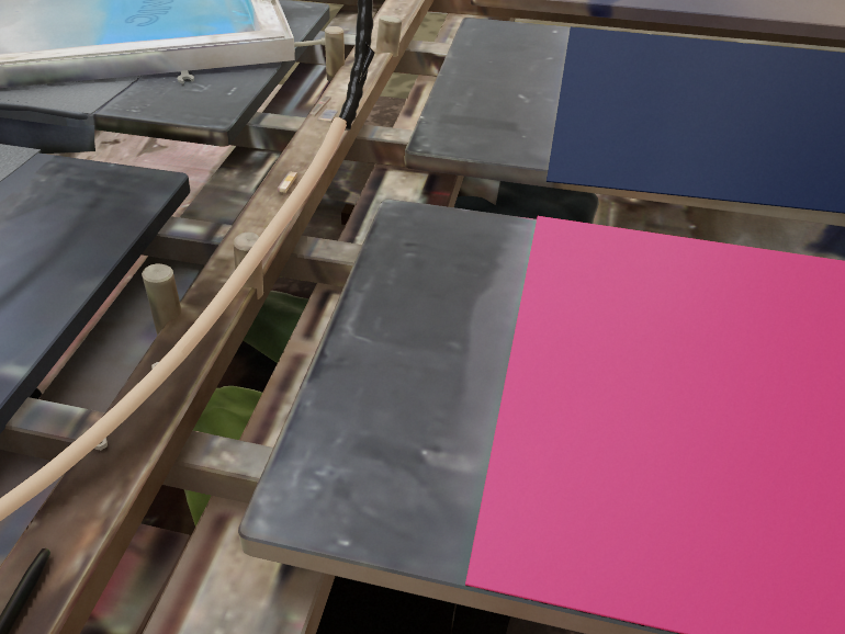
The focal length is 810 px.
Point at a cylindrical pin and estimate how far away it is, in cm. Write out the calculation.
Position in the image: (153, 274)
Endpoints: (155, 264), (169, 320)
Size in pixels = sqrt((169 - 155)**2 + (320 - 264)**2) = 58 px
Physical size ~ 4.4 cm
Depth = focal length * physical size / size in pixels = 810 * 4.4 / 58 = 61.4 cm
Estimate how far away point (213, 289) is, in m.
0.66
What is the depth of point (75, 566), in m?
0.47
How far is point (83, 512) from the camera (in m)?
0.49
